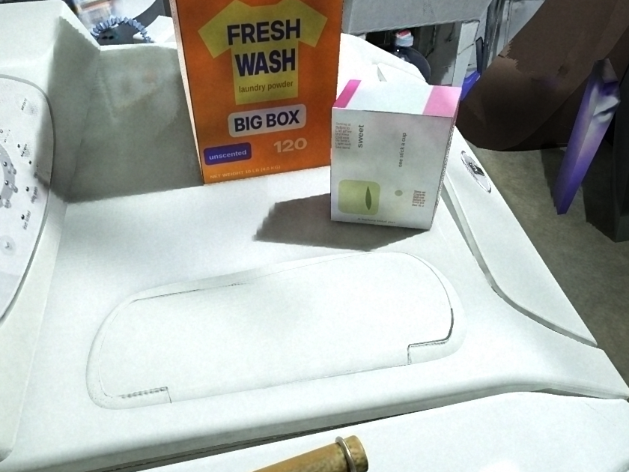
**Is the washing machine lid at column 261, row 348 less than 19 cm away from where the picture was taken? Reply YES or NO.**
NO

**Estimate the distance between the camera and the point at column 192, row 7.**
45.5 cm

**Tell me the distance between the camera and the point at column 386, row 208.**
54.3 cm

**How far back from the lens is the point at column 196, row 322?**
46.2 cm

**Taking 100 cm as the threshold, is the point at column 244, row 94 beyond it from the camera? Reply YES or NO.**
NO

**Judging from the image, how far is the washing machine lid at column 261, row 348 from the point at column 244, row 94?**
25.7 cm

